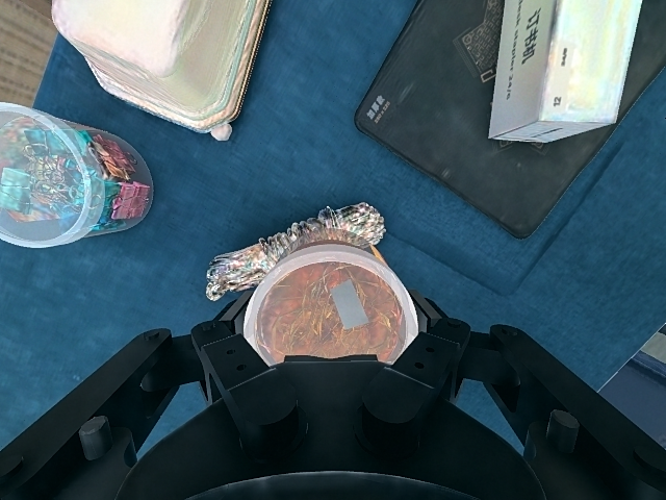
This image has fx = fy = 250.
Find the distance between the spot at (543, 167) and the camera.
Somewhere near 25.1 cm.
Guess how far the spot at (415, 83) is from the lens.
The camera is 23.2 cm from the spot at (415, 83).
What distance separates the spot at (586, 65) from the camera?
About 17.7 cm from the camera.
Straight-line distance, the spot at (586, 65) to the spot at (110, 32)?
I get 32.5 cm.
